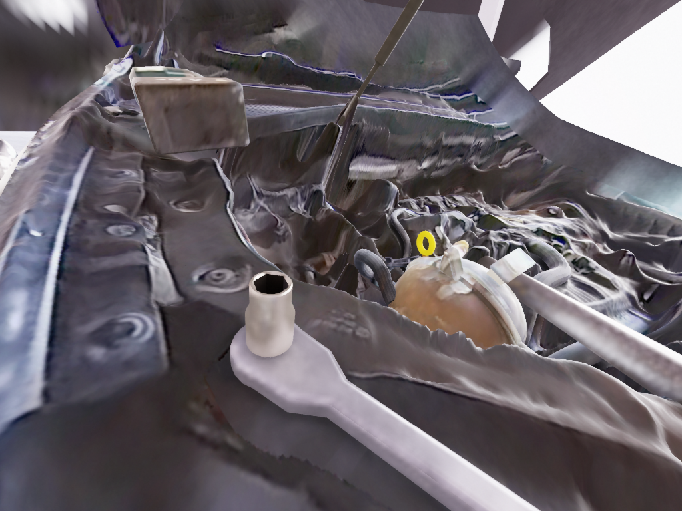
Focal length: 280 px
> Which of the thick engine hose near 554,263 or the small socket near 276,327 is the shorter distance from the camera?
The small socket
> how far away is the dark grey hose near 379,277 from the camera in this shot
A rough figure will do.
0.34 m
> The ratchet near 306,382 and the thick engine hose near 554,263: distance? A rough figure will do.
0.51 m
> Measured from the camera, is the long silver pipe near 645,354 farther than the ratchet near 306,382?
Yes
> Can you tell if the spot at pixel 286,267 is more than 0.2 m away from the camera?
Yes
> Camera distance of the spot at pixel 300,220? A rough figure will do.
0.55 m
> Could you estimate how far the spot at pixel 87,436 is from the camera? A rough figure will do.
0.11 m
